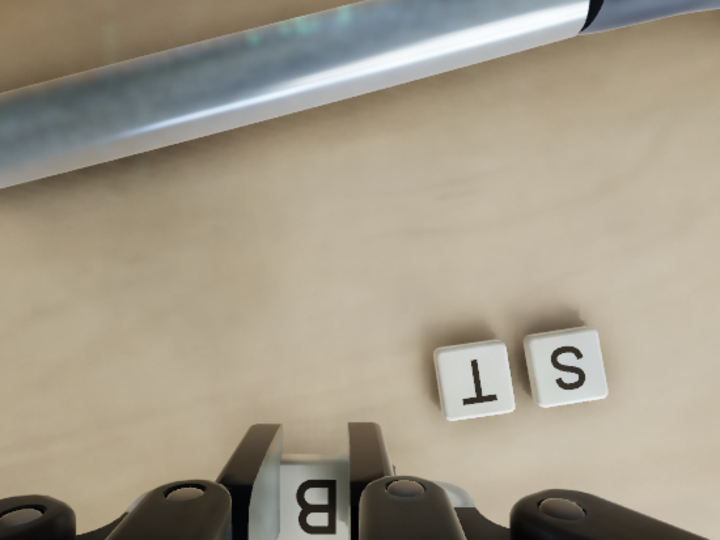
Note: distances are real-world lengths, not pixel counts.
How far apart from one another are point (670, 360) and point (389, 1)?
11.8cm

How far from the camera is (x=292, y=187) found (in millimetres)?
136

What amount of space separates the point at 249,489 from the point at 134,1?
133 mm

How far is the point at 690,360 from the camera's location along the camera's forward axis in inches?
5.45

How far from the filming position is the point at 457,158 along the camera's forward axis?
0.452ft

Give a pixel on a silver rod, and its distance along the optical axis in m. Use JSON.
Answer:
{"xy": [32, 128], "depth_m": 0.110}

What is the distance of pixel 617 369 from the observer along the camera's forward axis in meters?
0.138

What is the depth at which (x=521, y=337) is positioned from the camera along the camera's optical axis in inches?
5.40

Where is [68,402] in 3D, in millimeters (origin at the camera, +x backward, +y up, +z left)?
(-133, -36, 78)

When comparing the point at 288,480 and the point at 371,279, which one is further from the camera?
the point at 371,279

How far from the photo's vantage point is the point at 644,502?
137mm

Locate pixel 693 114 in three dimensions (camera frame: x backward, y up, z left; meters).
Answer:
(-0.140, 0.044, -0.093)

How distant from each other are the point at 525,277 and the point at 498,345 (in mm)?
21

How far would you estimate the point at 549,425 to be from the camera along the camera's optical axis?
13.7 centimetres

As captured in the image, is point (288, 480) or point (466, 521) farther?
point (288, 480)

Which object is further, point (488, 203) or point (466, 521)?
point (488, 203)

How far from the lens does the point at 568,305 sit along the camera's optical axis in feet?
0.452

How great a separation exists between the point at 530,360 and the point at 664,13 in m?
0.089
